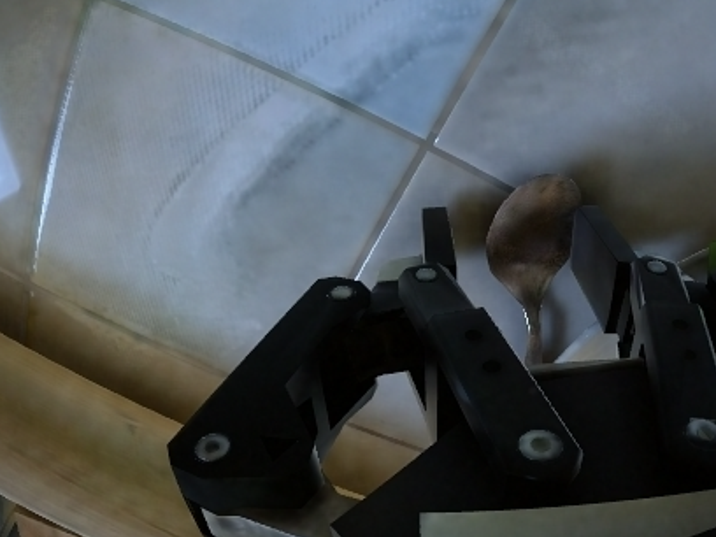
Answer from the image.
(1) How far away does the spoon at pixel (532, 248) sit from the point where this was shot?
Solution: 173 mm
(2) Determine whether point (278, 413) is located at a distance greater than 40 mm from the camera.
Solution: Yes
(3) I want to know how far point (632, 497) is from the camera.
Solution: 70 mm
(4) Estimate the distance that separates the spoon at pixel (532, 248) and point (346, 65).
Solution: 79 mm
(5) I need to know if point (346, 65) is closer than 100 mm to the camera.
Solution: No
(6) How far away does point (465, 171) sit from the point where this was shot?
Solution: 166 mm
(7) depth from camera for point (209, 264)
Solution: 187 mm
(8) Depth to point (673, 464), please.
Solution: 69 mm
